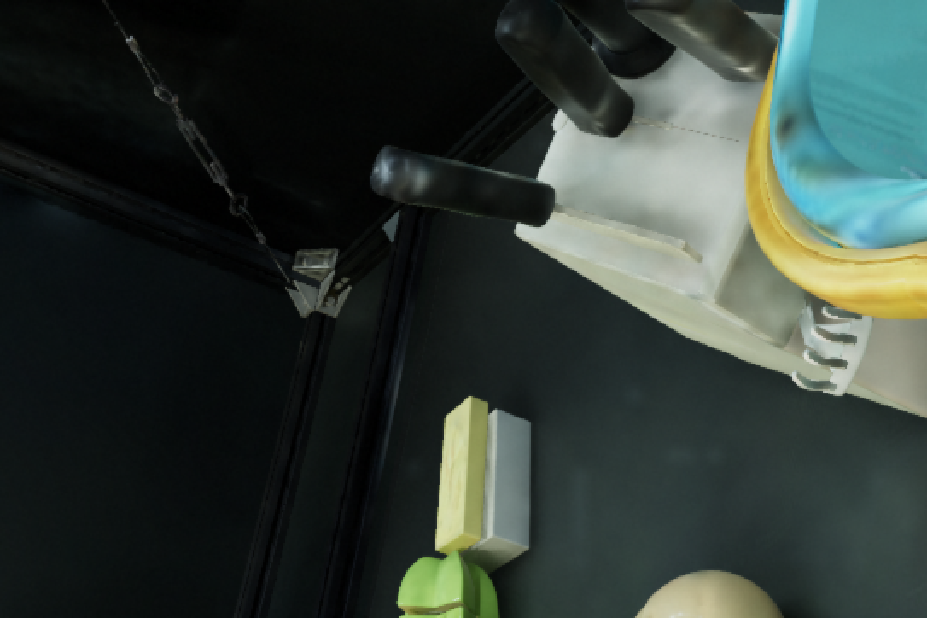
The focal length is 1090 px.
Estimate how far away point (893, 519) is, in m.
0.324
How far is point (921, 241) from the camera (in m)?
0.185
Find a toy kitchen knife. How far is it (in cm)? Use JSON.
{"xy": [542, 24], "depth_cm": 25.1}
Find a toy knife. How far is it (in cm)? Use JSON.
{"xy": [413, 181], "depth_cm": 24.6}
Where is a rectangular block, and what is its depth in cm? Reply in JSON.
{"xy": [509, 449], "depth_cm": 52.9}
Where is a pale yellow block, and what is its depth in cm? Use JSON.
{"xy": [458, 535], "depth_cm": 50.3}
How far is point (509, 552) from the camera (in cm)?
51.0
